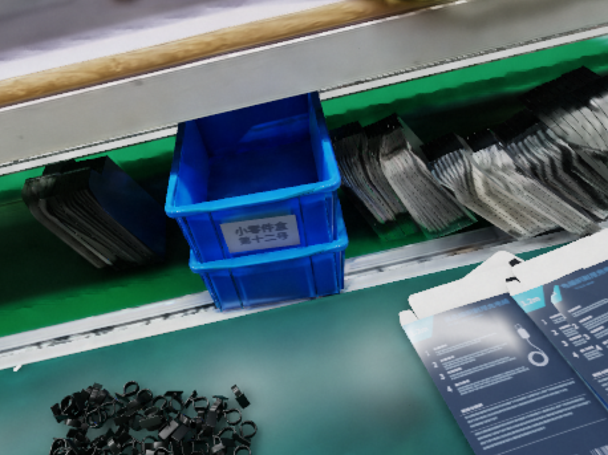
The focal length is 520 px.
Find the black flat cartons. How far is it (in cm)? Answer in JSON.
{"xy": [90, 195], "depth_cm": 47.0}
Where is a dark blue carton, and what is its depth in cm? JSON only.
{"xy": [456, 332], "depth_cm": 40.6}
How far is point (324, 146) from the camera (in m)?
0.408
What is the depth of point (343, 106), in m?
0.695
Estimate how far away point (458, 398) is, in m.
0.369
